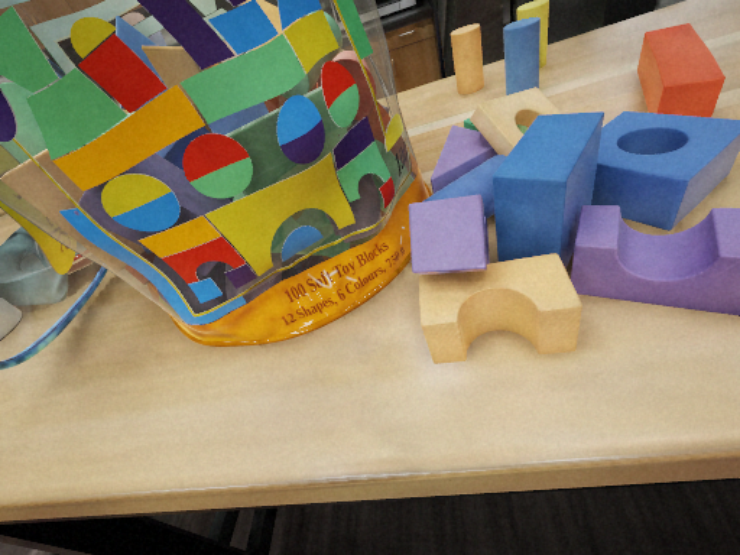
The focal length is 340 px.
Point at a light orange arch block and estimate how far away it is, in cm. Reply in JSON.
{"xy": [487, 302], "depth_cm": 18.8}
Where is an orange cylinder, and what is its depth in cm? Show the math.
Pixel: (466, 64)
Endpoints: (454, 60), (482, 58)
Apparent size = √((482 - 454)² + (60 - 58)²) = 28 px
Physical size ≈ 3.8 cm
Depth = focal length × physical size / apparent size = 340 × 3.8 / 28 = 46.1 cm
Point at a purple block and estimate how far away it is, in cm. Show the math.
Pixel: (434, 252)
Endpoints: (410, 237), (488, 232)
Apparent size = √((488 - 410)² + (237 - 232)²) = 78 px
Physical size ≈ 4.2 cm
Depth = focal length × physical size / apparent size = 340 × 4.2 / 78 = 18.3 cm
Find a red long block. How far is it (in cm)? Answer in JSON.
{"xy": [671, 75], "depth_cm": 28.2}
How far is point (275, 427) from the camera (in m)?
0.202
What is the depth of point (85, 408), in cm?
26.1
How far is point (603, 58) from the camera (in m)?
0.441
